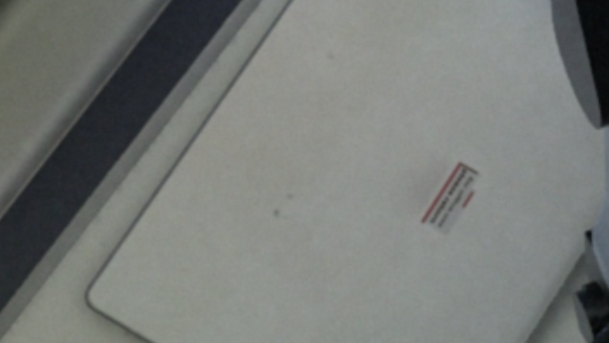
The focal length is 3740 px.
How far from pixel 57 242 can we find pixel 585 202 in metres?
0.302

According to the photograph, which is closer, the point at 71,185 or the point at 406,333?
the point at 406,333

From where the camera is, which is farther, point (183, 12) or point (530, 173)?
point (183, 12)

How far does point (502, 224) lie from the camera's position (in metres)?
2.119

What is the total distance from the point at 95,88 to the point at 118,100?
0.509ft

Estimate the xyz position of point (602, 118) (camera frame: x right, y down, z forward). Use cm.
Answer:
(14.0, -2.5, 174.8)

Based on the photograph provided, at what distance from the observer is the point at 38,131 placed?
2117mm

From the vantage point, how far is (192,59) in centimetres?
228.2

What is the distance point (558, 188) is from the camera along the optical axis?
2.126 meters

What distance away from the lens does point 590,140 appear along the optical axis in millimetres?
2136

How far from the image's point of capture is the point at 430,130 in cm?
214.0

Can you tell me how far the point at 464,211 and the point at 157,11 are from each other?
209mm

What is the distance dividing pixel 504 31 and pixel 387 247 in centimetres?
14.9

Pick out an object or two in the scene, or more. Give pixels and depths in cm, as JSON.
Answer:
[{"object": "closed silver laptop", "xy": [290, 254], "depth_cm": 211.6}]

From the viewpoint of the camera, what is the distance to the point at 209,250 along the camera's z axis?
211.8cm

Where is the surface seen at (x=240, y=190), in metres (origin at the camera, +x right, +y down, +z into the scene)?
(-0.036, 0.011, 2.130)

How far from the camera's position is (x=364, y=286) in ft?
6.916
